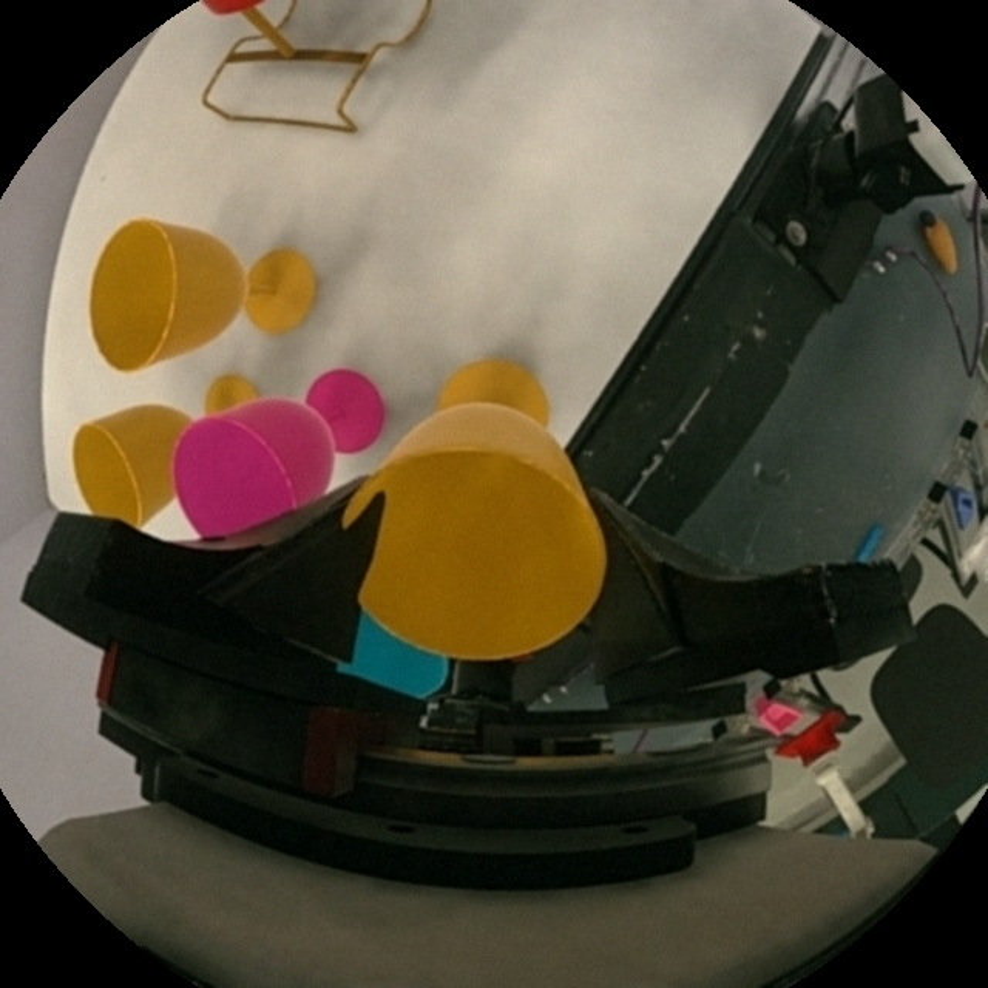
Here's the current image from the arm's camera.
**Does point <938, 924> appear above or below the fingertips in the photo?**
below

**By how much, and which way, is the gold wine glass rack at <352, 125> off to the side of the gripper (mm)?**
left 113 mm

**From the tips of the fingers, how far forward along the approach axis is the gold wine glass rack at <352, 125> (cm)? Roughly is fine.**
approx. 26 cm

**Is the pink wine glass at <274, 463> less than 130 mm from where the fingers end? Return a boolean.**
false

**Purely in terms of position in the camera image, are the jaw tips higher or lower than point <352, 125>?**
lower

